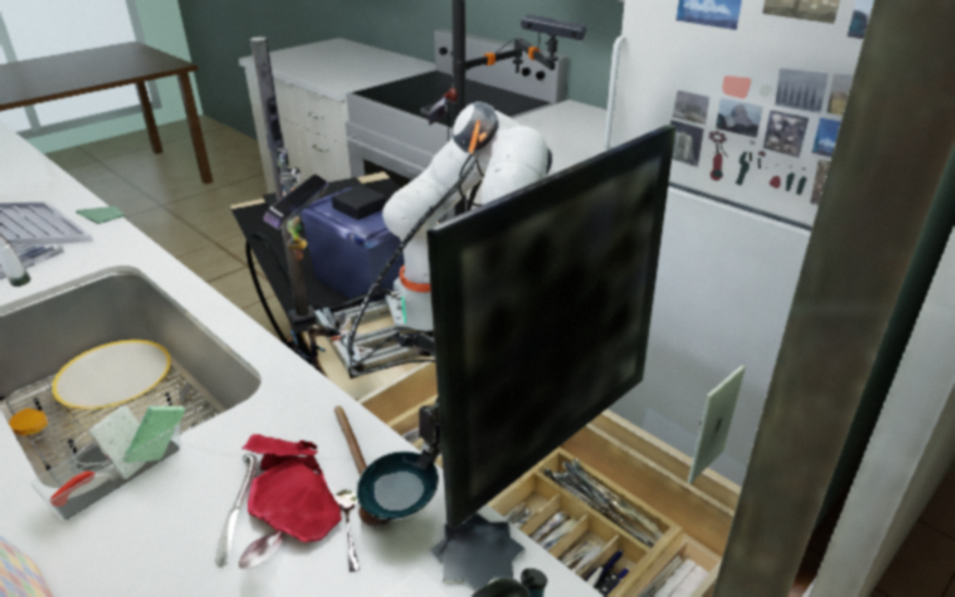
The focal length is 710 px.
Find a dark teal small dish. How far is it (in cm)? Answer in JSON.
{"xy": [417, 485], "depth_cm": 111.5}
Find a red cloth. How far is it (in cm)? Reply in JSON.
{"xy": [311, 502], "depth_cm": 113.4}
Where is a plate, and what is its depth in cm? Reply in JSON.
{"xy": [105, 372], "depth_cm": 180.1}
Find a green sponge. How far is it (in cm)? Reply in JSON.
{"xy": [148, 429], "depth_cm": 118.9}
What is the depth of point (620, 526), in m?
1.32
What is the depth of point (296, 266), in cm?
186.6
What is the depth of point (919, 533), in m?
2.21
